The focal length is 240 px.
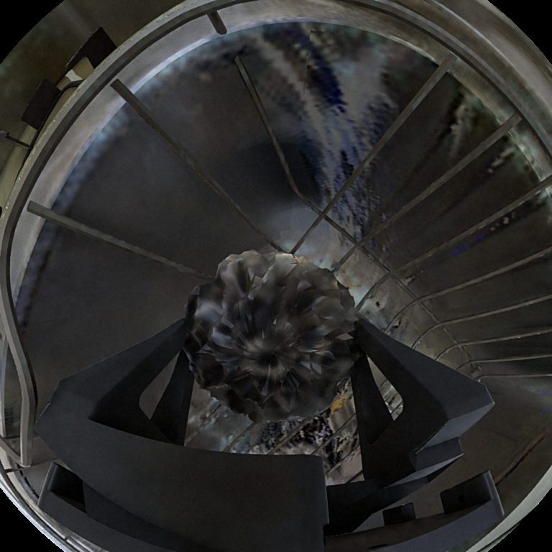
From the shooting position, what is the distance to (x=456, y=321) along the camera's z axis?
10.5cm

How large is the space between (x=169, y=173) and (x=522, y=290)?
16.8cm

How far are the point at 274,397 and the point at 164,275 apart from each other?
0.080 m

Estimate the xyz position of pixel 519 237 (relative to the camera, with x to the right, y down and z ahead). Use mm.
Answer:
(100, -16, 61)

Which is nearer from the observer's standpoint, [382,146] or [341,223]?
[382,146]

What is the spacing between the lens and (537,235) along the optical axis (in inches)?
2.02

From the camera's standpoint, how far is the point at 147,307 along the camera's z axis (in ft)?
0.394

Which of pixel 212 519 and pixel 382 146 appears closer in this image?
pixel 212 519

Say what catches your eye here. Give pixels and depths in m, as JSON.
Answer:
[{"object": "steel wool scourer", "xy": [249, 321], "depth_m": 0.084}, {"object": "wire sink basket", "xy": [246, 77], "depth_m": 0.054}]

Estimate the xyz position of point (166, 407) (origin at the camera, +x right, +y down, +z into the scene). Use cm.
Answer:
(-4.8, 5.7, 8.6)

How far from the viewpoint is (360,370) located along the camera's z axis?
0.097 m

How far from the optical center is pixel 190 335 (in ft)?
0.307

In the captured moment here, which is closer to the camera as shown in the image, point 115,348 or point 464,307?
point 115,348

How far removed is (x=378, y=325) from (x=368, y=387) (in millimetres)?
161

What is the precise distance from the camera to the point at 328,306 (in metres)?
0.089

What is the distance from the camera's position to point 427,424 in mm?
44

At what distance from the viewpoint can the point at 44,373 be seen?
6.1cm

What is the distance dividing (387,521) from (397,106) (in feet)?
0.508
